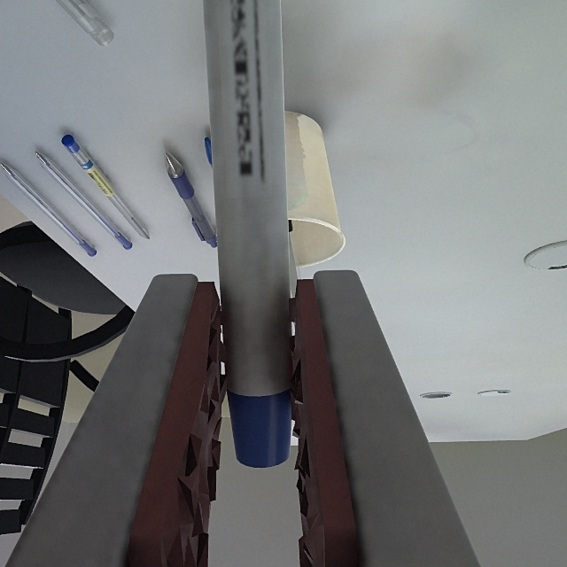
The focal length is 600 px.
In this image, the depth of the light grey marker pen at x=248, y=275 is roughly 6.9 cm.
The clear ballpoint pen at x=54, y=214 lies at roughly 42.9 cm from the camera.
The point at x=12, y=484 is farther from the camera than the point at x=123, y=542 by 126.6 cm.
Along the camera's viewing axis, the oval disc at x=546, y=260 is 54.3 cm out.
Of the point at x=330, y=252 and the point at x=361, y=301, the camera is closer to the point at x=361, y=301.
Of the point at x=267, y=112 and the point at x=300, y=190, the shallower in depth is the point at x=267, y=112.
